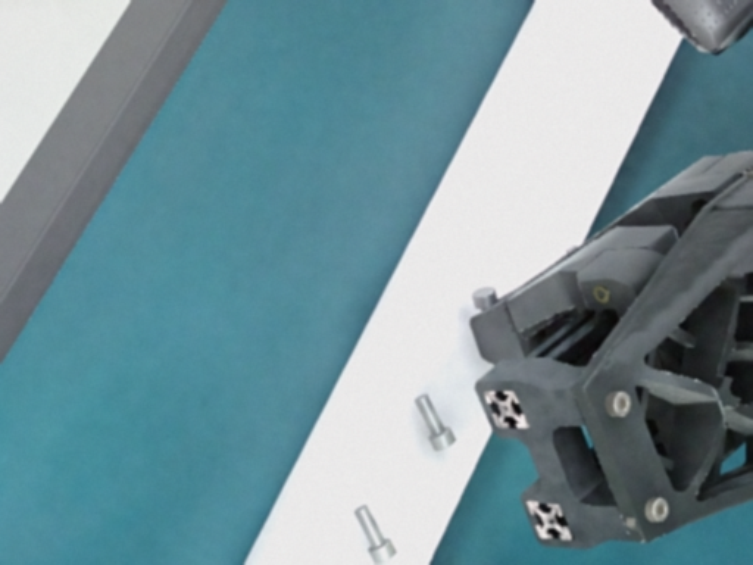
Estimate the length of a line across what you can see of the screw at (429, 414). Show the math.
Actual size ~ 1.6 cm
Opposite edges: (420, 395), (446, 448)
Apparent size = sqrt((446 - 420)**2 + (448 - 395)**2) = 59 px
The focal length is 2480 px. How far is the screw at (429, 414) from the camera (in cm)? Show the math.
Distance from the camera = focal length * actual size / apparent size = 2480 * 1.6 / 59 = 67.3 cm
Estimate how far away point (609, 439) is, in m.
0.555
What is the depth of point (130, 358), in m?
0.623
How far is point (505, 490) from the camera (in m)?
0.713
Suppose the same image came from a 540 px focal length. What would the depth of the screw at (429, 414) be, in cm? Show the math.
Distance from the camera = focal length * actual size / apparent size = 540 * 1.6 / 59 = 14.6 cm
